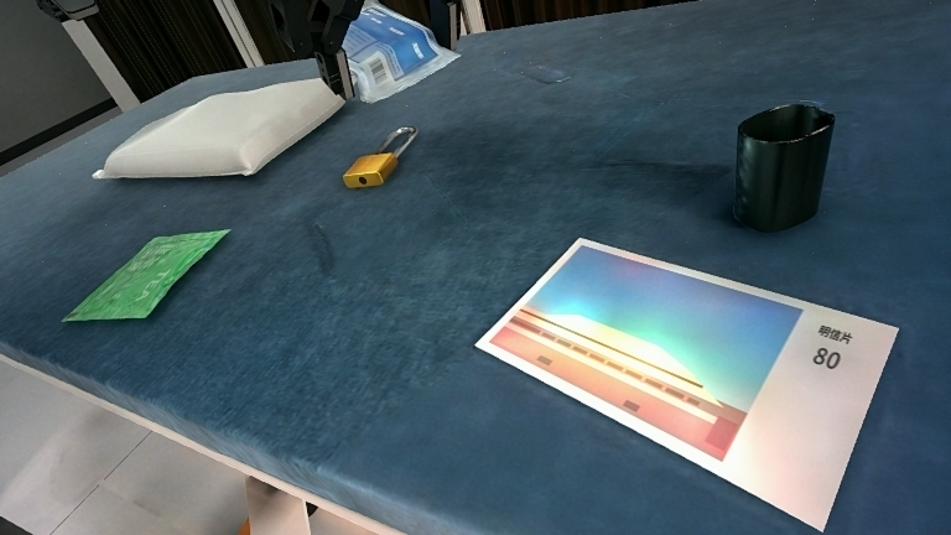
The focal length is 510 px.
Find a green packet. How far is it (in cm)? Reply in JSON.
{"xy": [154, 266], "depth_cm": 38.4}
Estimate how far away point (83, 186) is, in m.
0.627
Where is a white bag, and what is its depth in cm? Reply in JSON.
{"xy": [244, 140], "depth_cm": 48.7}
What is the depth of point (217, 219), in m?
0.442
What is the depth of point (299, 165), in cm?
49.1
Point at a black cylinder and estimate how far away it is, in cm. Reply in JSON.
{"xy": [796, 169], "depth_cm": 22.8}
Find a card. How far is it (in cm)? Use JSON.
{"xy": [736, 399], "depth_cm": 18.7}
